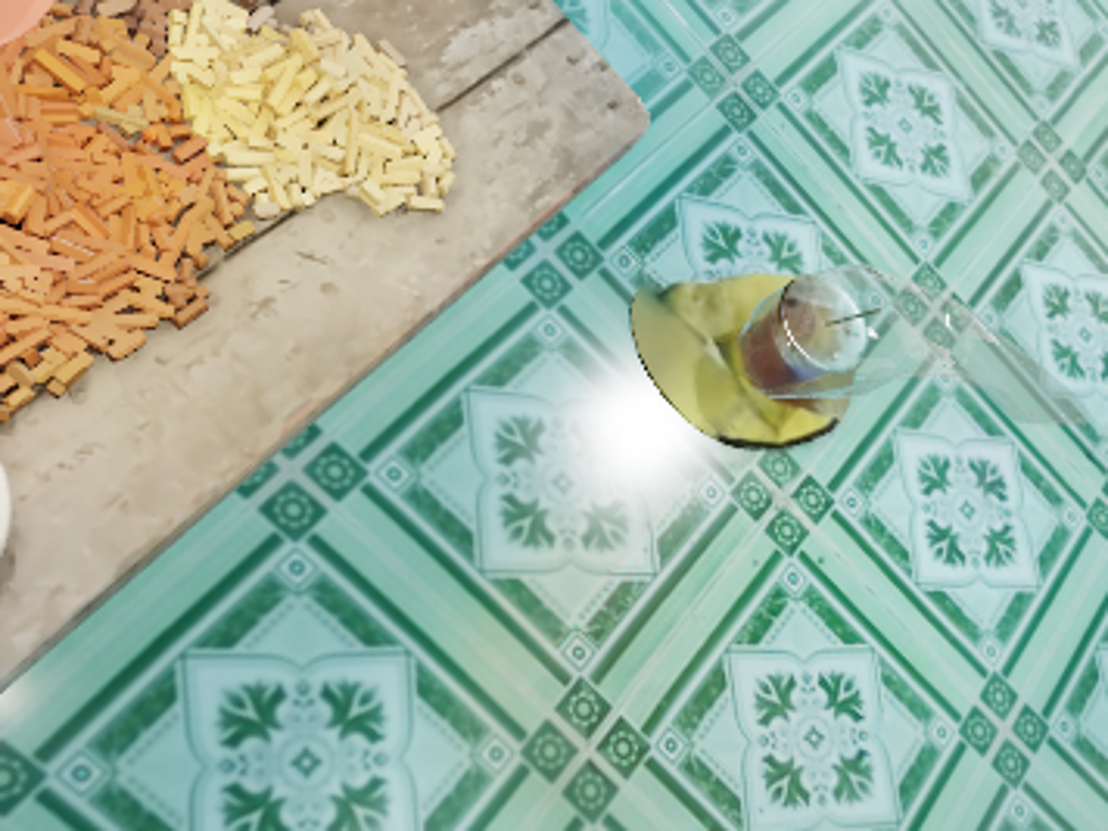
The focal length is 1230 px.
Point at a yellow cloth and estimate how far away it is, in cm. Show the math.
Position in the image: (698, 375)
Endpoints: (698, 280), (780, 447)
Size in pixels = sqrt((780 - 698)^2 + (447 - 280)^2) = 186 px
True size ≈ 17.5 cm
Depth = focal length * true size / size in pixels = 1230 * 17.5 / 186 = 115.7 cm
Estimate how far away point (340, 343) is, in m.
0.633
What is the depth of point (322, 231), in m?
0.647
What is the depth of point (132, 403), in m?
0.574
